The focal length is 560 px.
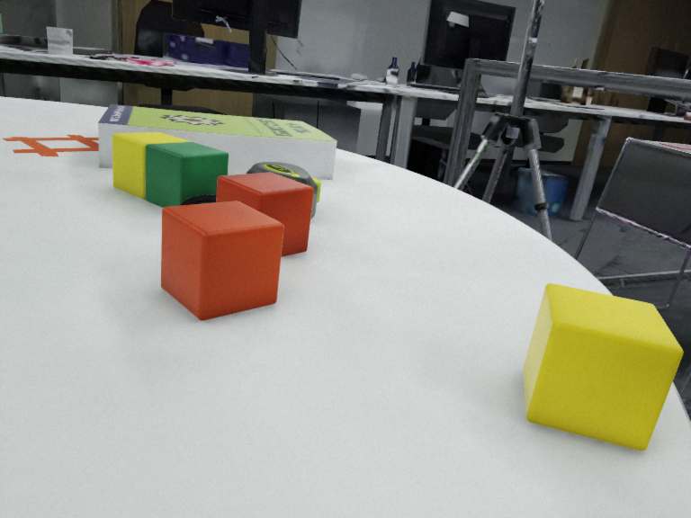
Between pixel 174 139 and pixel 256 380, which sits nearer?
pixel 256 380

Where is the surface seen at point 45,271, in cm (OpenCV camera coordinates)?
(-17.7, 0.7, 32.8)

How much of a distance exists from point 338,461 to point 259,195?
0.20 metres

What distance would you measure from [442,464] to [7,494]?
0.15 m

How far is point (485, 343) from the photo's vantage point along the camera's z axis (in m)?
0.31

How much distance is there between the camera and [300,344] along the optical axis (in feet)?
0.93

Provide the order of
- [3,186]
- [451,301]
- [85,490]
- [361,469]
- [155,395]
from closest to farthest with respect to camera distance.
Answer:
[85,490]
[361,469]
[155,395]
[451,301]
[3,186]

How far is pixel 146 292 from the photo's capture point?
0.32 metres

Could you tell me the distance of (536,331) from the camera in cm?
26.7

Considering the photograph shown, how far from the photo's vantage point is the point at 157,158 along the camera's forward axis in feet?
1.51

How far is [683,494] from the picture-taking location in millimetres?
213

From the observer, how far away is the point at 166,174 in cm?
45.7

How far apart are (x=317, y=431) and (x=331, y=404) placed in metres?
0.02

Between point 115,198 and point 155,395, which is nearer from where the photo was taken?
point 155,395

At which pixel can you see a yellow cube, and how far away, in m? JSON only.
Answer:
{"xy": [571, 388], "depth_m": 0.233}

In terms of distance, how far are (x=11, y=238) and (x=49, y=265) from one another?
0.183 ft

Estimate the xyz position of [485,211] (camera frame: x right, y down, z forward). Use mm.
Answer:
(152, -51, 605)

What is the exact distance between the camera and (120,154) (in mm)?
493

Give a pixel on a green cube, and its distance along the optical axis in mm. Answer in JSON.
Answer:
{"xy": [181, 166], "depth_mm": 444}
